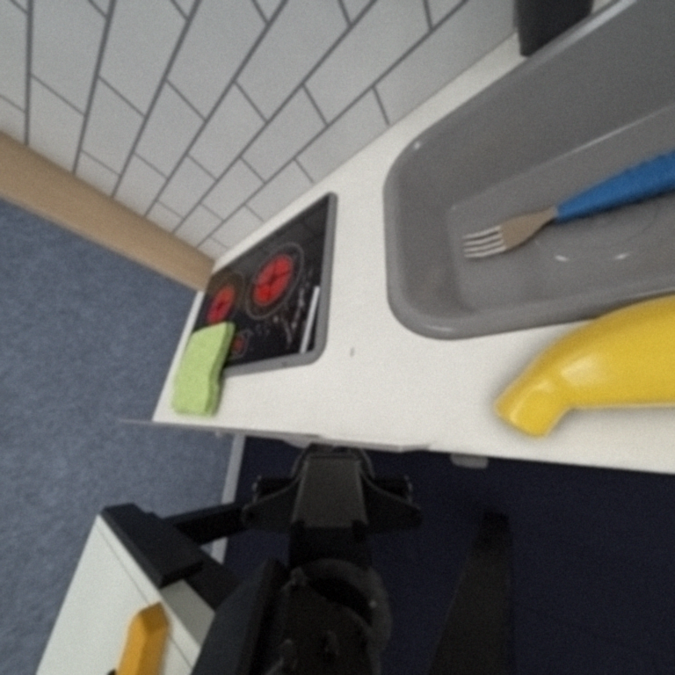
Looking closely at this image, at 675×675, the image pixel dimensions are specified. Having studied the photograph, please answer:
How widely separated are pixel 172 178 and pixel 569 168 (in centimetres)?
41.7

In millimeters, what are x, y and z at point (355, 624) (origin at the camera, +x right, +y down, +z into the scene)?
(6, 91, 69)

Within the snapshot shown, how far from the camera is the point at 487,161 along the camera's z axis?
0.603ft

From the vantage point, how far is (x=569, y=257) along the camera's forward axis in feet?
0.478

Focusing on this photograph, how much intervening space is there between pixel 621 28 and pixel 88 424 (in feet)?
3.661

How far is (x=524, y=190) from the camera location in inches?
7.06

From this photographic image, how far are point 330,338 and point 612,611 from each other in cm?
62.9

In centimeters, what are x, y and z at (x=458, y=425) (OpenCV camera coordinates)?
(5.8, 4.2, 10.4)

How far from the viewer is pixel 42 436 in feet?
1.868

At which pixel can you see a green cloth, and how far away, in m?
(195,364), 0.267 m

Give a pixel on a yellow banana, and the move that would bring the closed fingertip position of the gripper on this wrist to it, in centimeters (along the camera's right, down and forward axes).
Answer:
(610, 345), offset (8.4, -9.9, -12.6)

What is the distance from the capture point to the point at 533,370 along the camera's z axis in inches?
3.17

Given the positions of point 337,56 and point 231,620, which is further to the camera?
point 337,56

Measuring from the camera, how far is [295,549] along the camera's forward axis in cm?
7.8

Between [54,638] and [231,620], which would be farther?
[54,638]

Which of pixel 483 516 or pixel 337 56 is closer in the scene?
pixel 337 56

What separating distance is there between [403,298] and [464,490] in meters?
0.563

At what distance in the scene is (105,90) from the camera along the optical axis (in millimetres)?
212

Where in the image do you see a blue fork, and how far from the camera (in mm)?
[640, 179], 125 mm

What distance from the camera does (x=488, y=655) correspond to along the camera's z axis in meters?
0.154
